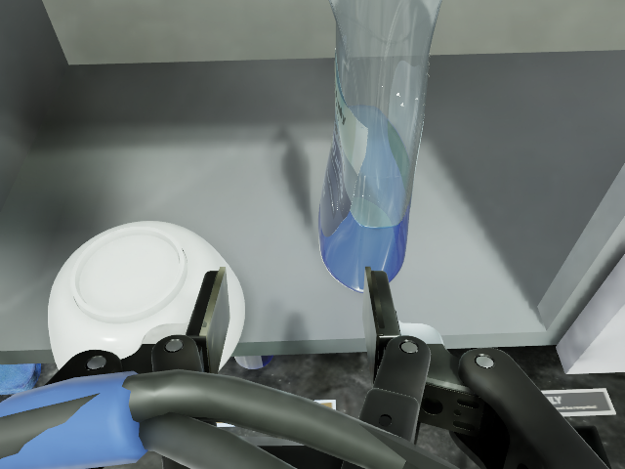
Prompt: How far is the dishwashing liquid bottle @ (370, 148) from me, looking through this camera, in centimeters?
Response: approximately 23.8 cm

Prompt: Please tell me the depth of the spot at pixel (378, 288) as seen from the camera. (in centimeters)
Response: approximately 16.8 cm

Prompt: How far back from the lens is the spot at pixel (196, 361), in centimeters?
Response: approximately 13.5 cm

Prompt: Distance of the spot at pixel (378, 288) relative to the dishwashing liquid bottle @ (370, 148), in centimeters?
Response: approximately 9.0 cm

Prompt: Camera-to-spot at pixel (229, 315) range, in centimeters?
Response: approximately 18.7 cm

